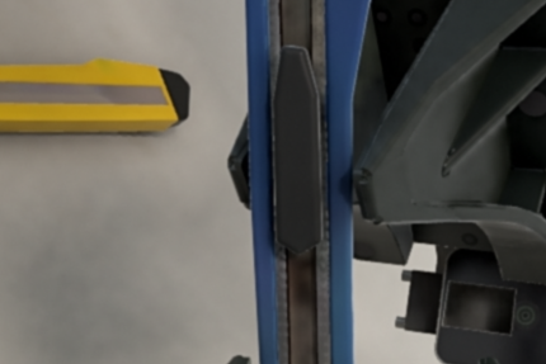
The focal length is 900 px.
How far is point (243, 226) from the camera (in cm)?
46.8
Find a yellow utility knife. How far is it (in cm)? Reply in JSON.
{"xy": [32, 107], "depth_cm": 36.5}
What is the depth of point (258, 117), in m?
0.159
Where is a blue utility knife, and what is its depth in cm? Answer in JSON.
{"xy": [296, 0], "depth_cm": 15.7}
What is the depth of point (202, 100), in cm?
48.3
